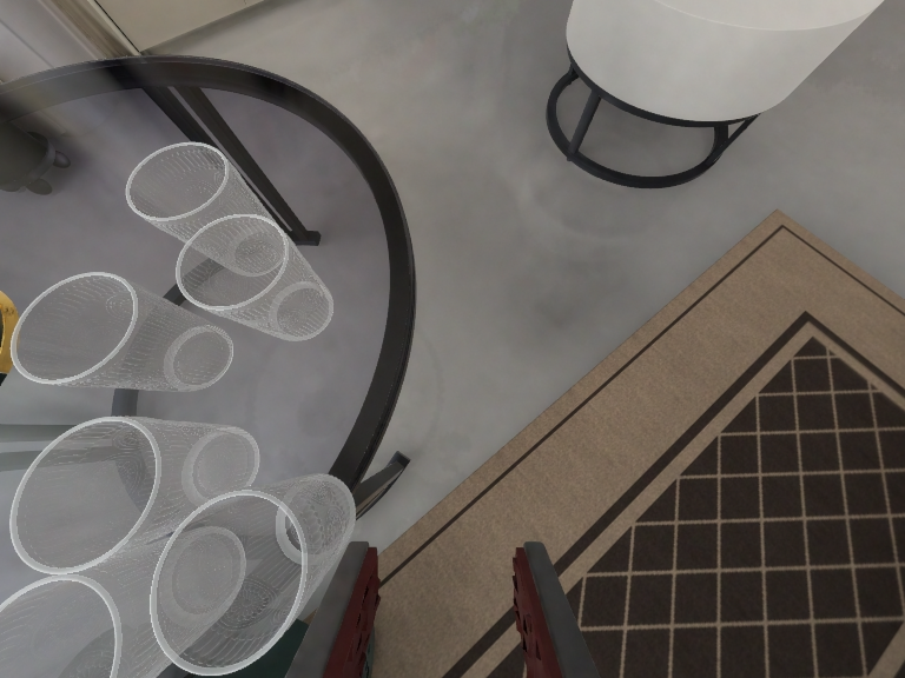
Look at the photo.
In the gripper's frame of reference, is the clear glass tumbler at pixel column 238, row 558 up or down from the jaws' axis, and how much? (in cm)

The gripper should go 10 centimetres down.

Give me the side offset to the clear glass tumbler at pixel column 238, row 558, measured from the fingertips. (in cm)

It's 14 centimetres left.

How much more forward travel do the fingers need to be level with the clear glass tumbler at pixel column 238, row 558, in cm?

10 centimetres from the fingertips.

